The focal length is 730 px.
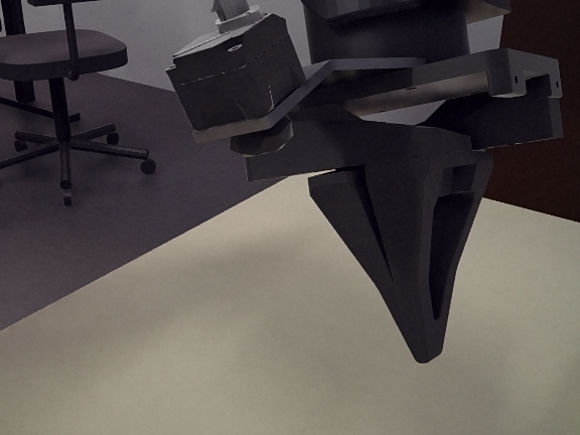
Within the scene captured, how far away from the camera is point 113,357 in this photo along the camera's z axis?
444mm

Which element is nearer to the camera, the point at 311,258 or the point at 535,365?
the point at 535,365

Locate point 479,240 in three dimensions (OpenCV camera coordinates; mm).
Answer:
(153, 18, 591)

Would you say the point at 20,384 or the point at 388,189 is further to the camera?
the point at 20,384

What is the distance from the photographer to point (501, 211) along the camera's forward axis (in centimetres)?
63.9

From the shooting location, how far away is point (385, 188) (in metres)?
0.24

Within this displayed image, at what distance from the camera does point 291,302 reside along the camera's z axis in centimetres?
50.3

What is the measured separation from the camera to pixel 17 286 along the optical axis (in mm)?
1988

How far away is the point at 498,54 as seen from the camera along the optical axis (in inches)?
8.35

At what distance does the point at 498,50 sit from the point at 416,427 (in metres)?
0.24

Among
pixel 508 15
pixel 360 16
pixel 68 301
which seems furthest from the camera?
pixel 508 15

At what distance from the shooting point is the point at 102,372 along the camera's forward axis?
0.43 metres

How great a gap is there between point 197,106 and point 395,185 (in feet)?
0.25

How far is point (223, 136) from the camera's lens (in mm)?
189

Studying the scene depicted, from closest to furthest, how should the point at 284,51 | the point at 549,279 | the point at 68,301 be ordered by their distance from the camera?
the point at 284,51
the point at 68,301
the point at 549,279

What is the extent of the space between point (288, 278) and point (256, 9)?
0.36 m

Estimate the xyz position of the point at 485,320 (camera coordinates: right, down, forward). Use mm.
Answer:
(130, 69, 487)

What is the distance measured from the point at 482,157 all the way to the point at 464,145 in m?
0.01

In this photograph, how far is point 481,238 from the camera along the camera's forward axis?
0.59 metres

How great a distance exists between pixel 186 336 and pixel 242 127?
0.996 ft

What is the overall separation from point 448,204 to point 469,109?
0.120 ft

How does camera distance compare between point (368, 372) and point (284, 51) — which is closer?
point (284, 51)

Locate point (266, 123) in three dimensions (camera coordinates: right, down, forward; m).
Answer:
(-0.006, -0.023, 0.180)
